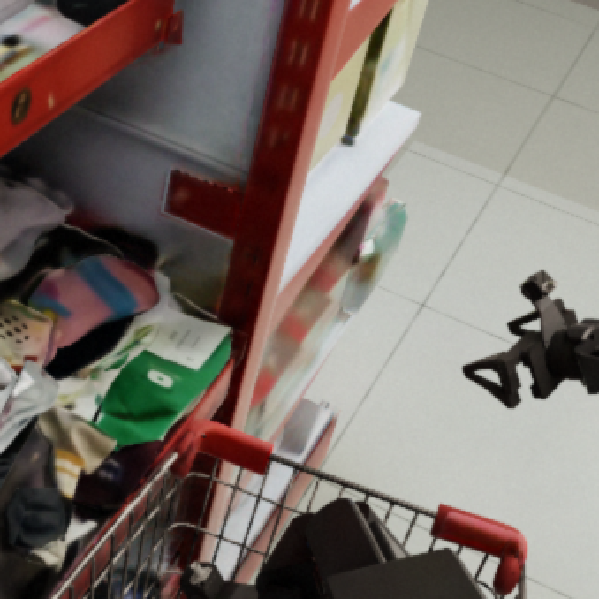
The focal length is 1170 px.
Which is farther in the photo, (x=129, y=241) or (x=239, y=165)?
(x=129, y=241)

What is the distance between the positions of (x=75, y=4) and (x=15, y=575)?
0.419 meters

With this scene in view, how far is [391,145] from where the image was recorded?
4.794ft

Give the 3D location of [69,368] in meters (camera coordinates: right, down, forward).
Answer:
(-0.197, 0.059, 0.992)

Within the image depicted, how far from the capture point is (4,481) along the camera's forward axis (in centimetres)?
84.9

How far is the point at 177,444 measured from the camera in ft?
3.208

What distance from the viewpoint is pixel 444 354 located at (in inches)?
94.45

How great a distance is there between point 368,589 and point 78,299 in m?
0.487

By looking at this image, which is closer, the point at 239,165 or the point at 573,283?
the point at 239,165

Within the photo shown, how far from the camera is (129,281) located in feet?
3.534

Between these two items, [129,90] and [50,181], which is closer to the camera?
[129,90]

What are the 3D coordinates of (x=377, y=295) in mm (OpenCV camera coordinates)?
(165, -7, 2508)

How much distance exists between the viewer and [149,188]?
3.536ft

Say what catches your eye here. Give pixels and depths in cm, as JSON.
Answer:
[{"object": "wire shopping cart", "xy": [223, 439], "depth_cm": 100.9}, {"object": "red shelf", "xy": [15, 90], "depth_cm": 73.4}]

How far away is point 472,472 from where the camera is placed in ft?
7.033

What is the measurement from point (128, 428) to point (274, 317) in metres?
0.325

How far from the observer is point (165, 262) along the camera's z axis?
111.7 cm

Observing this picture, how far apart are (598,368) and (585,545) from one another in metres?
0.863
